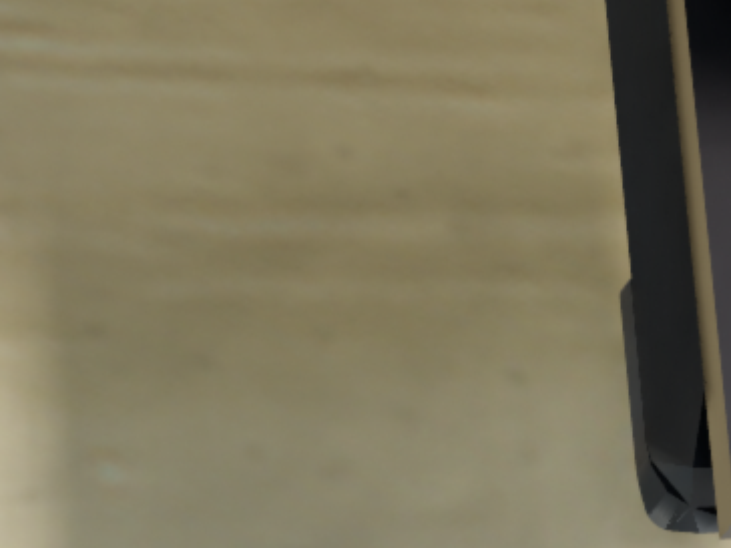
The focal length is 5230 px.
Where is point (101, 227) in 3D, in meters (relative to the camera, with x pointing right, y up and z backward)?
(-0.024, 0.004, -0.480)

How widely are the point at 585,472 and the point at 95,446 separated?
5.3cm

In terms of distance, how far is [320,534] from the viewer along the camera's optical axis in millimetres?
481

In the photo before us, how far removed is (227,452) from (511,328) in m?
0.04

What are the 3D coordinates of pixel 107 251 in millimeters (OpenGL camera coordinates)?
(-24, 2, -479)

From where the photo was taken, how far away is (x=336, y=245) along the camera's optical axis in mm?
492

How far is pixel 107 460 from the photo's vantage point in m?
0.47

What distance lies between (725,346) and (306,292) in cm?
11.3

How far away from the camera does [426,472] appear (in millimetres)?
489

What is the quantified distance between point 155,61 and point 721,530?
0.12 m

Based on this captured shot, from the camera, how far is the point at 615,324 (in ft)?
1.66

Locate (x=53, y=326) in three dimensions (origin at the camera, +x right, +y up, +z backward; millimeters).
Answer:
(-28, -5, -474)

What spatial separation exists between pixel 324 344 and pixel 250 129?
22 mm

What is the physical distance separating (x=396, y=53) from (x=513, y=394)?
3.5 centimetres

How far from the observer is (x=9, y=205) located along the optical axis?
47.5 cm

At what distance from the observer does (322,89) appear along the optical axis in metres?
0.50

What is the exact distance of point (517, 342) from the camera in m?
0.50

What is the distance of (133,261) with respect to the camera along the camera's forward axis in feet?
1.57
